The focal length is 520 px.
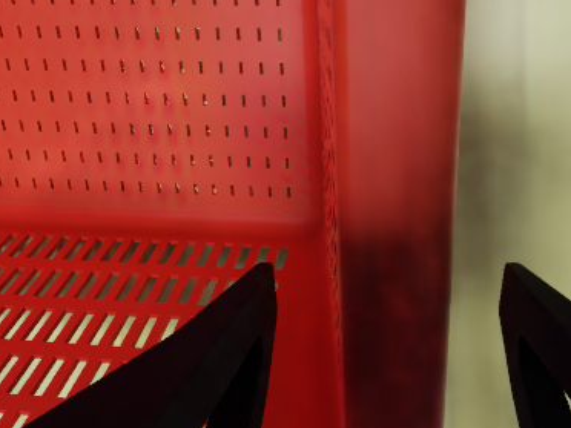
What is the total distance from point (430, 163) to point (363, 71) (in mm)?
19

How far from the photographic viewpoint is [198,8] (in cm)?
17.9

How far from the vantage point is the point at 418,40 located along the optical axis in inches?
2.91

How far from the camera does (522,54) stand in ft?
0.53

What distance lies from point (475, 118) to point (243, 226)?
0.321 ft

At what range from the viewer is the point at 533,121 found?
0.17 meters

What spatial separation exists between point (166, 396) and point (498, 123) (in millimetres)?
150

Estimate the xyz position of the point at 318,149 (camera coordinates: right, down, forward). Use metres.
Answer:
(0.013, -0.024, 0.189)

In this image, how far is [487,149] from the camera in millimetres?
180

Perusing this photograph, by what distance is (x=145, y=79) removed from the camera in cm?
19.5

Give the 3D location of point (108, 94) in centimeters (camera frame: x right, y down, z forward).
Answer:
(-6.4, -4.6, 20.3)

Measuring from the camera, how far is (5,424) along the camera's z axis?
163 mm

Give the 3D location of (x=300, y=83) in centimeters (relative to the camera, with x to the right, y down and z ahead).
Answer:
(0.6, -4.7, 18.1)

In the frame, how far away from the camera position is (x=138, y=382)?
6.9 cm

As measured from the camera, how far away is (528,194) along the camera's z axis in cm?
18.3

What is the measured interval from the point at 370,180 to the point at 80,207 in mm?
170
